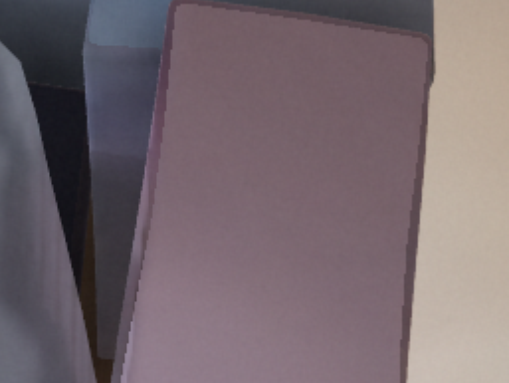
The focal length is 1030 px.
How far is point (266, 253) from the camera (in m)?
0.128
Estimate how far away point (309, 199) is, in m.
0.129
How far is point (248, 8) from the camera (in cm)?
13.1
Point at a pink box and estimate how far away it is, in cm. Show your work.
Location: (232, 247)
Opposite edges: (125, 298), (409, 336)
Size in the image = sqrt((409 - 125)^2 + (336 - 298)^2) = 287 px
True size ≈ 3.6 cm
Depth = focal length * true size / size in the image = 1030 * 3.6 / 287 = 12.9 cm
